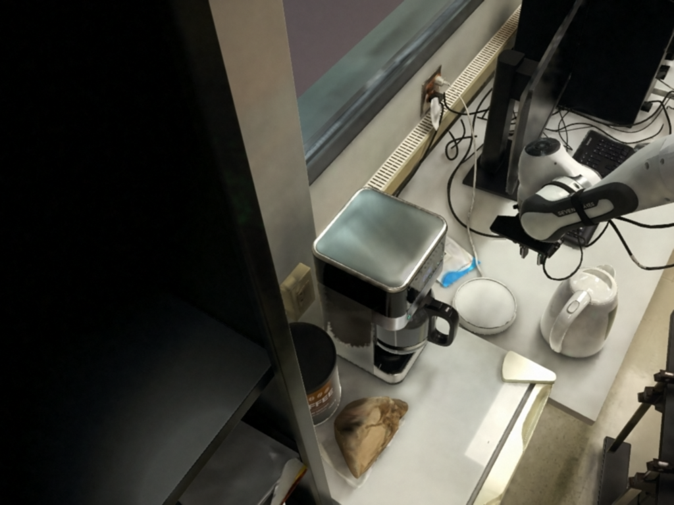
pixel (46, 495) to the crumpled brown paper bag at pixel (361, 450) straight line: 2.2 ft
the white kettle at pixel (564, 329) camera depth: 4.5 ft
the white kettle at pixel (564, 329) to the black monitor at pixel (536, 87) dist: 1.8 ft
